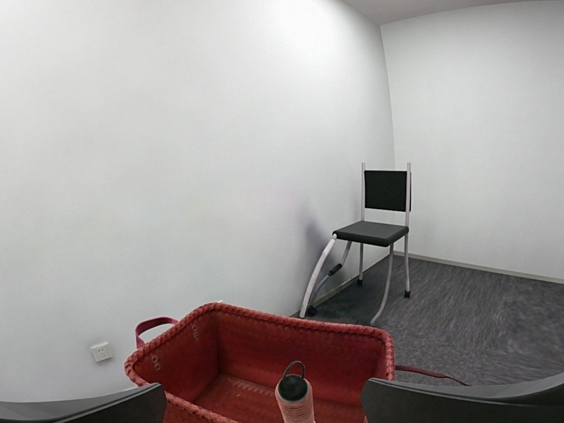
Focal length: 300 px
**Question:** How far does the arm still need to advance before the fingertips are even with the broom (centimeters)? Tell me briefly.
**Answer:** Approx. 6.2 centimetres.

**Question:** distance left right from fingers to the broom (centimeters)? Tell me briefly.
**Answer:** Just about 3.3 centimetres right.

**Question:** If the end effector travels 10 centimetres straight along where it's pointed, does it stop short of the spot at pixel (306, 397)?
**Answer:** no

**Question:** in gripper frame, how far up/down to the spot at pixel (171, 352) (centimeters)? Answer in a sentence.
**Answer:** The up/down move of the end effector in its own frame that lines it up with the spot at pixel (171, 352) is 28.9 centimetres down.

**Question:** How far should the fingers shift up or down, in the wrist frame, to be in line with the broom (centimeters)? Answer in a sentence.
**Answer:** Go 10.8 centimetres down.

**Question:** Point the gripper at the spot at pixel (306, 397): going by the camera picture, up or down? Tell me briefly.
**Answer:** In the picture, down.

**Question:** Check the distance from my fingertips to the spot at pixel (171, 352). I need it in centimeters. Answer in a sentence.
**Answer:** The fingertips are 44.1 centimetres from the spot at pixel (171, 352).

